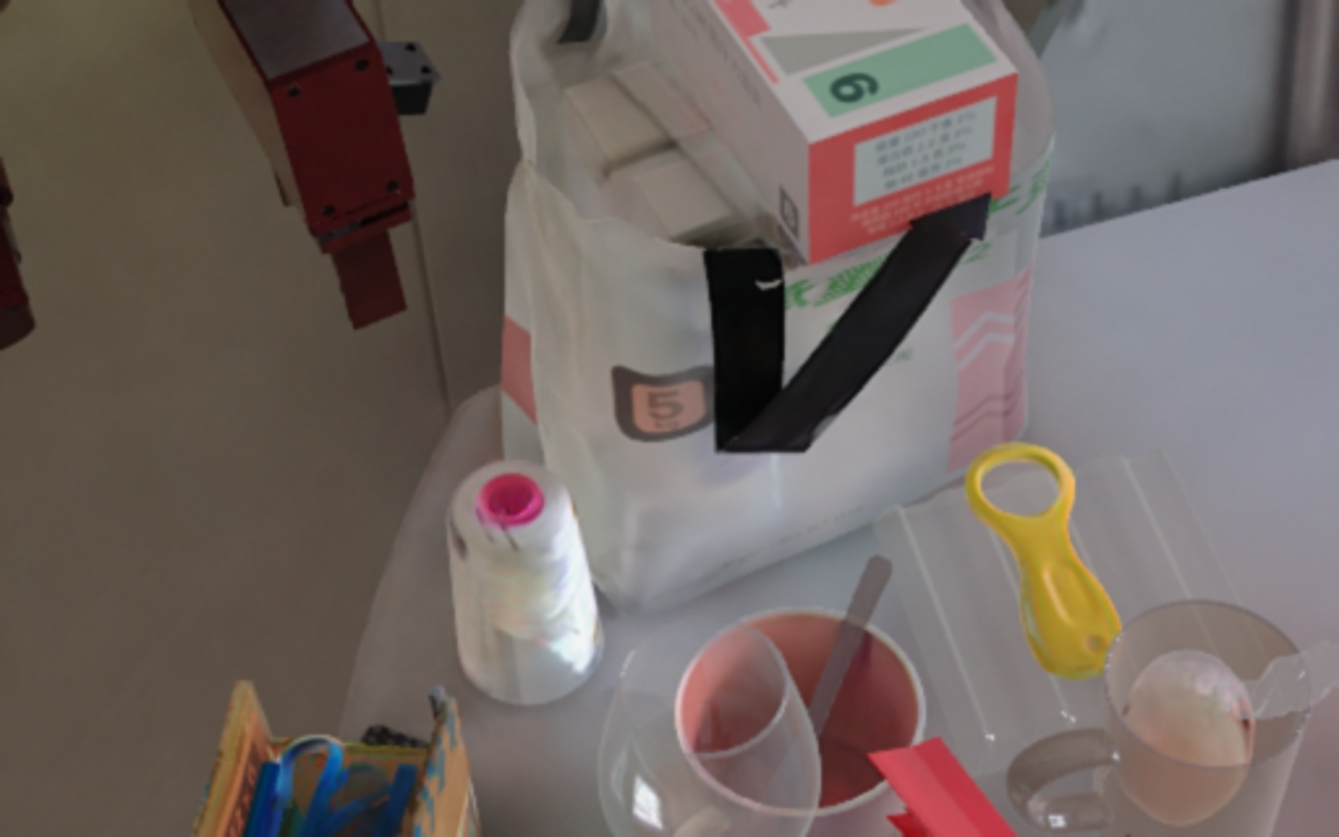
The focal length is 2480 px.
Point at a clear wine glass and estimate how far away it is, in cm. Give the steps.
Pixel: (725, 710)
Opposite edges: (604, 725), (813, 725)
Apparent size = 813 - 604 = 209 px
Actual size ≈ 7.2 cm
Distance = focal length * actual size / apparent size = 2480 * 7.2 / 209 = 85.4 cm
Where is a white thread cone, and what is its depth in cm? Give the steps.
Pixel: (516, 602)
Opposite edges: (452, 589), (590, 575)
Apparent size = sqrt((590 - 452)^2 + (589 - 575)^2) = 139 px
Actual size ≈ 5.8 cm
Distance = focal length * actual size / apparent size = 2480 * 5.8 / 139 = 103.5 cm
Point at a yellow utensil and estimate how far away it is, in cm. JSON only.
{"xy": [1039, 500], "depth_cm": 110.2}
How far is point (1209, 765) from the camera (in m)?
0.966
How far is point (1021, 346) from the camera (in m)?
1.104
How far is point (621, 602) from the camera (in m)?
1.101
